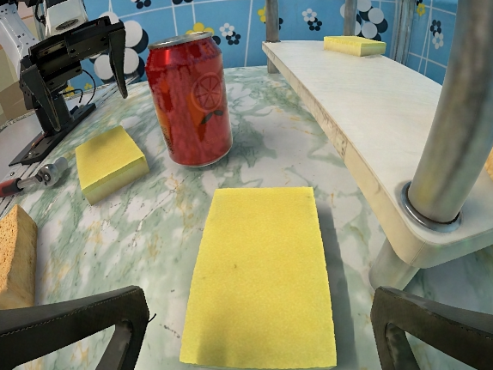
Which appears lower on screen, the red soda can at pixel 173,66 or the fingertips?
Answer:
the fingertips
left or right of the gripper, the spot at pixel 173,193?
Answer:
left
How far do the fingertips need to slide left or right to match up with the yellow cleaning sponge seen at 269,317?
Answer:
3 mm right
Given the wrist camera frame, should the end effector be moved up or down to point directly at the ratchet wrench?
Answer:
up
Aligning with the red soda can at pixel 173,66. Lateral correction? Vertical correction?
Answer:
66 mm left / 111 mm up
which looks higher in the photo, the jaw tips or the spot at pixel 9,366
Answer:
the jaw tips
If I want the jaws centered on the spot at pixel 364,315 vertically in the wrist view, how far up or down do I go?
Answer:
38 mm down
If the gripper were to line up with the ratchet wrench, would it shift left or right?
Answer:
left
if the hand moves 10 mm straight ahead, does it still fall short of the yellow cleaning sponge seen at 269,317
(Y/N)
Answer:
Y
